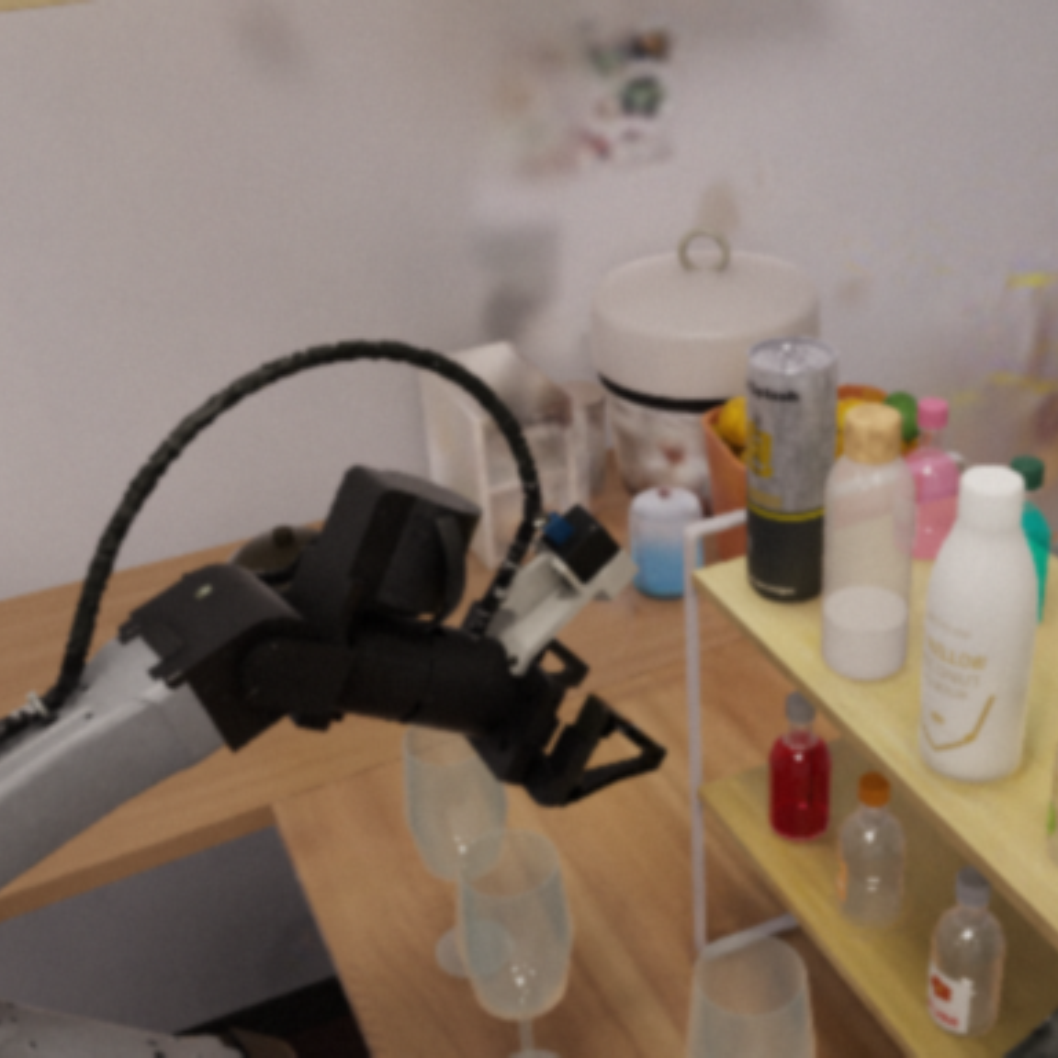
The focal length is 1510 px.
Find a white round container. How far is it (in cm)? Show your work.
Location: (731, 304)
Endpoints: (589, 312), (820, 312)
Apparent size = 820 − 589 = 231 px
Actual size ≈ 24.9 cm
Depth = focal length × actual size ÷ apparent size = 1510 × 24.9 ÷ 231 = 162.8 cm
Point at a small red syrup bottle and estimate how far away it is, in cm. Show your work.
Location: (800, 764)
Endpoints: (769, 781), (831, 781)
Apparent size = 831 − 769 = 62 px
Actual size ≈ 4.0 cm
Depth = focal length × actual size ÷ apparent size = 1510 × 4.0 ÷ 62 = 97.4 cm
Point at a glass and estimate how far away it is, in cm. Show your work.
Location: (502, 971)
Endpoints: (457, 943), (572, 943)
Apparent size = 572 − 457 = 115 px
Actual size ≈ 7.2 cm
Depth = focal length × actual size ÷ apparent size = 1510 × 7.2 ÷ 115 = 94.5 cm
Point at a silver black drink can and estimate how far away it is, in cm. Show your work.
Location: (781, 475)
Endpoints: (792, 336), (792, 603)
Apparent size = 603 − 336 = 267 px
Actual size ≈ 16.0 cm
Depth = focal length × actual size ÷ apparent size = 1510 × 16.0 ÷ 267 = 90.5 cm
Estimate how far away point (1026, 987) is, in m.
0.874
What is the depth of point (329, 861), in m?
1.240
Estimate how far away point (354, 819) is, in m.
1.284
